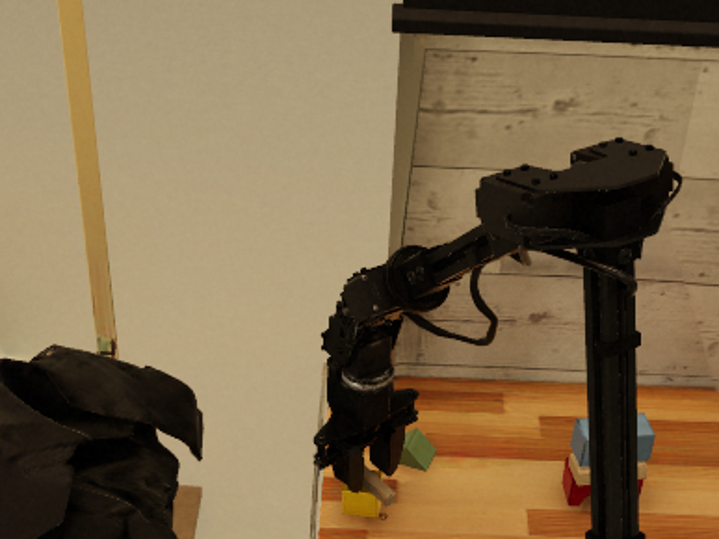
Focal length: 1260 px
**Question:** Depth-wise, the spot at column 355, row 445 or the spot at column 532, row 171: which comes first? Reply in plain English.
**Answer:** Of the spot at column 355, row 445 and the spot at column 532, row 171, nearest the camera position is the spot at column 532, row 171.

**Question:** Tell which is farther away: the spot at column 134, row 433 or the spot at column 389, row 326. Reply in plain English.
**Answer:** Comparing the spot at column 389, row 326 and the spot at column 134, row 433, the more distant object is the spot at column 134, row 433.

**Question:** Between the spot at column 322, row 515 and the black jacket seen at column 26, row 512, what's the distance? In cm, please. Reply in plain English.
**Answer:** The segment joining the spot at column 322, row 515 and the black jacket seen at column 26, row 512 has a length of 23.6 cm.

**Question:** Give me the direct distance from the spot at column 389, row 326 to the spot at column 329, row 508. In cm, please. Reply in plain English.
**Answer:** Measured point to point, the spot at column 389, row 326 and the spot at column 329, row 508 are 18.3 cm apart.

**Question:** Would you say the spot at column 322, row 515 sits under 200 cm away from the camera?
**Answer:** yes

**Question:** Could you estimate how far the black jacket seen at column 26, row 512 is from the camera? In cm, please. Reply in plain English.
**Answer:** From where the picture was taken, the black jacket seen at column 26, row 512 is about 100.9 cm away.

**Question:** How far off is the spot at column 541, row 510 from whoever took this picture? In cm, please. Reply in plain English.
**Answer:** The camera depth at the spot at column 541, row 510 is 104.3 cm.

**Question:** the depth at the spot at column 329, row 508? In cm, please. Reply in plain English.
**Answer:** Looking through the camera, the spot at column 329, row 508 is about 103.8 cm away.

